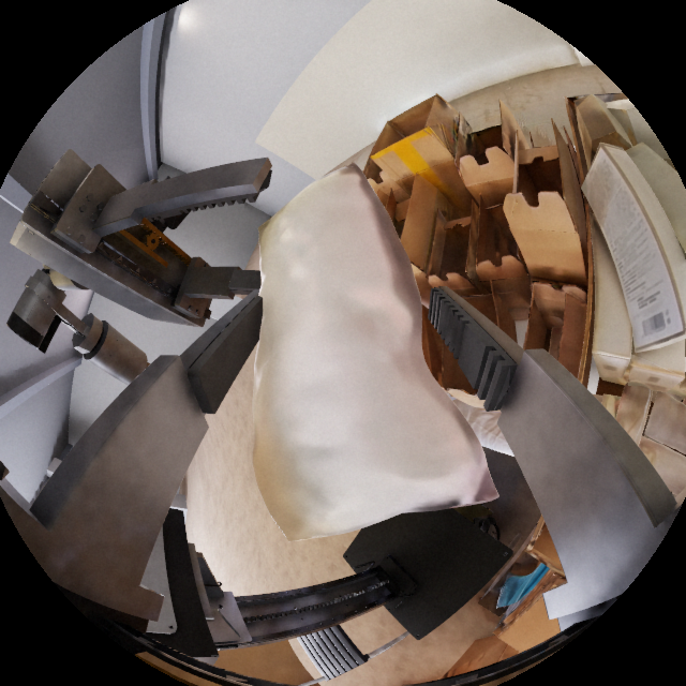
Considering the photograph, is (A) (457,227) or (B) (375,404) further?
(A) (457,227)

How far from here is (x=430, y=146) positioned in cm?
40.3

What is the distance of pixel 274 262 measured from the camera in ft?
0.288

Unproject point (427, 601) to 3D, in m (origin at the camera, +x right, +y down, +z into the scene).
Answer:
(0.272, 0.837, 0.504)

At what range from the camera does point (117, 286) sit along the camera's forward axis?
0.374 feet

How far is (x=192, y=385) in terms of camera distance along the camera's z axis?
1.84 inches

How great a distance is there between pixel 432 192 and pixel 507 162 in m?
0.187

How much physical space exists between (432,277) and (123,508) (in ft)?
1.549

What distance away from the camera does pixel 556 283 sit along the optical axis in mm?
276

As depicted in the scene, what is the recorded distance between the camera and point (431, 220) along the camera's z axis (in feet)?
1.535

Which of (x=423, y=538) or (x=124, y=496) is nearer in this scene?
(x=124, y=496)

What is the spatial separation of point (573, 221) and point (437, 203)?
0.365 m

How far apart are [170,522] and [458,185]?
901mm

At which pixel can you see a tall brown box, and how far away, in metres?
[536,210], 0.199 metres

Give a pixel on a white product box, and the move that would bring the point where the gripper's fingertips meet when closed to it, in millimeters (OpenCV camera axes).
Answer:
[594, 191], offset (279, -155, 59)

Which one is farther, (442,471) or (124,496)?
(442,471)

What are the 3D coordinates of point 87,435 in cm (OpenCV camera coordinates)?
(-3.7, 1.4, 2.3)

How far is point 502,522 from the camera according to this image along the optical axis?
0.709 m

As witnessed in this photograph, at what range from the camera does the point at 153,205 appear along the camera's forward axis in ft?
0.212
